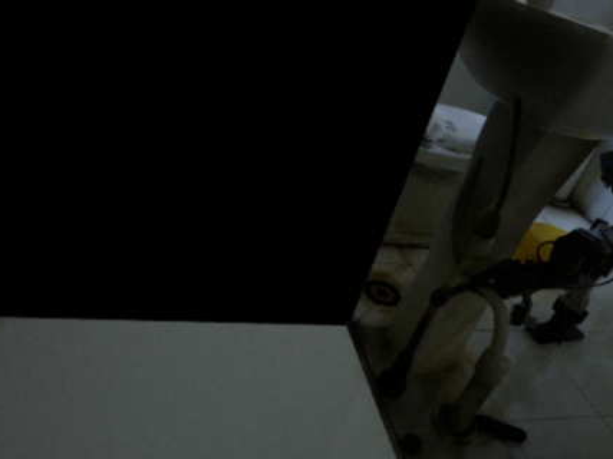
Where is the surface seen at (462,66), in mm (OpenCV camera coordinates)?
(667, -695, 2078)

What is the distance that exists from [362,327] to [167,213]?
592 mm

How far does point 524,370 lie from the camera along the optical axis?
1307mm

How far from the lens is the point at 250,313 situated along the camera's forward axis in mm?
1218

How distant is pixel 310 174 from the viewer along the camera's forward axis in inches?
40.54

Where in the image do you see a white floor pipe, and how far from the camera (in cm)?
(460, 426), 105.6 cm

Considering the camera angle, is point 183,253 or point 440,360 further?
point 440,360

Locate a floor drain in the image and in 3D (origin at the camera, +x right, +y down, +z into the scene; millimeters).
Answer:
(384, 291), at (234, 189, 1481)

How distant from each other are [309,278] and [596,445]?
788 millimetres

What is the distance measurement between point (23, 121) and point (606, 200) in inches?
93.50

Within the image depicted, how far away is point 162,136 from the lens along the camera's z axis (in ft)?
3.022

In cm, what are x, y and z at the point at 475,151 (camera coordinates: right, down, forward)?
(34.8, -16.1, 99.9)

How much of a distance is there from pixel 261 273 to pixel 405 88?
51.9 cm

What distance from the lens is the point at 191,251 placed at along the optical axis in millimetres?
1079

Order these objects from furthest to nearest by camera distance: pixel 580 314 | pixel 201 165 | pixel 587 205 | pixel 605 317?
pixel 587 205 → pixel 605 317 → pixel 580 314 → pixel 201 165

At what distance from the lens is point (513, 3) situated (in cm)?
80.3

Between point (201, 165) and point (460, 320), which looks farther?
point (460, 320)

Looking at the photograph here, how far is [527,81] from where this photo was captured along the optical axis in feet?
2.599

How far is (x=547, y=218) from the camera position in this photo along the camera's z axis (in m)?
2.249
